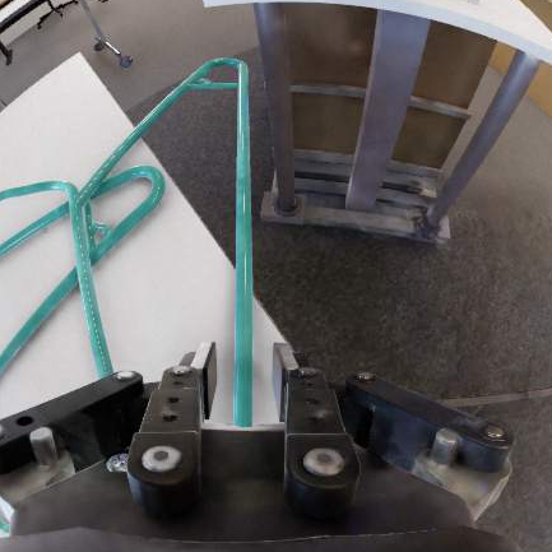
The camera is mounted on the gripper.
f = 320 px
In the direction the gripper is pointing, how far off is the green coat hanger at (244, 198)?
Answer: about 2.2 in
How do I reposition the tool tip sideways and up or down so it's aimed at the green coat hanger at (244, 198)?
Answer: 0.0 in right; 3.3 in up
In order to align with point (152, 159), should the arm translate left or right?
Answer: left
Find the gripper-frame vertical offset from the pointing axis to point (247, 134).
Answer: 5.5 in up
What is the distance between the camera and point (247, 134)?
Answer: about 8.5 in
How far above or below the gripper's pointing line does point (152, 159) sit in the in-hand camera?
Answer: 4.8 in up
